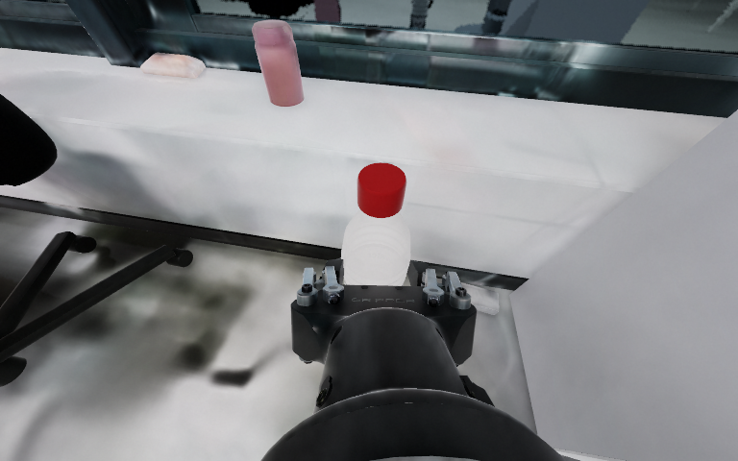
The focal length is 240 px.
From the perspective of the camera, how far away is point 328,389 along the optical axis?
0.207ft

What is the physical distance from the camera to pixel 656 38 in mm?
479

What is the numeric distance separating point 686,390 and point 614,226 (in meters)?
0.215

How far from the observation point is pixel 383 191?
140 millimetres

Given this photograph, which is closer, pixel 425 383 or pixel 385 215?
pixel 425 383

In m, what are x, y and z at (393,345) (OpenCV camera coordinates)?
(0.007, 0.034, 0.070)

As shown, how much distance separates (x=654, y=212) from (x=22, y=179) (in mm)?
836

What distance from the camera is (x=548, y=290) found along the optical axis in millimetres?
493

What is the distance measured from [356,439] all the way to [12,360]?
836 mm

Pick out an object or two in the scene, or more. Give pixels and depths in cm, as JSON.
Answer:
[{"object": "black office chair", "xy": [40, 272], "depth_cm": 55.7}, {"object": "pink bottle", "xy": [280, 78], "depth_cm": 45.6}]

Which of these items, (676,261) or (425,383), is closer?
(425,383)

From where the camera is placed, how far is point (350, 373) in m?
0.064

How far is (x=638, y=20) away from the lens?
0.464m

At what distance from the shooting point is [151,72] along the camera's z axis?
0.585 m

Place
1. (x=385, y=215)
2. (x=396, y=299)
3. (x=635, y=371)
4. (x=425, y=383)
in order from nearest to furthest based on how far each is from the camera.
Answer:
(x=425, y=383) → (x=396, y=299) → (x=385, y=215) → (x=635, y=371)

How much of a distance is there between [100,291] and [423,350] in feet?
2.540

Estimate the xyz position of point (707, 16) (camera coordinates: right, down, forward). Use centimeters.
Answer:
(63.5, -40.1, 44.5)

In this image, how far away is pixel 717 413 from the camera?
0.764ft
